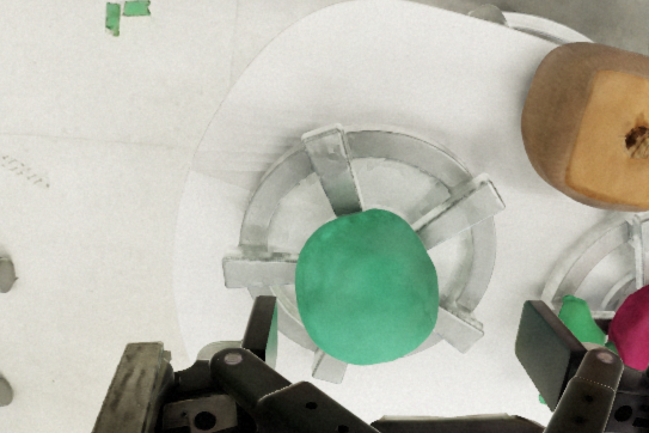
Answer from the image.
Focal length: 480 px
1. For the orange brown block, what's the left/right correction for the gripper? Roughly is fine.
right 9 cm
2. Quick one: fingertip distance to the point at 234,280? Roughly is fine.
9 cm
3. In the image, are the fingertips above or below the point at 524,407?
above
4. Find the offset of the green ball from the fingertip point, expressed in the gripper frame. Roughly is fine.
left 2 cm, up 1 cm, forward 1 cm
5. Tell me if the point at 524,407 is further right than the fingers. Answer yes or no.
yes
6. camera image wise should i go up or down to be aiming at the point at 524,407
down
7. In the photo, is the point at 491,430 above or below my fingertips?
below
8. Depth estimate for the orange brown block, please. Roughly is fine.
15 cm
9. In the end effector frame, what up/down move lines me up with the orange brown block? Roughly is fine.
up 7 cm
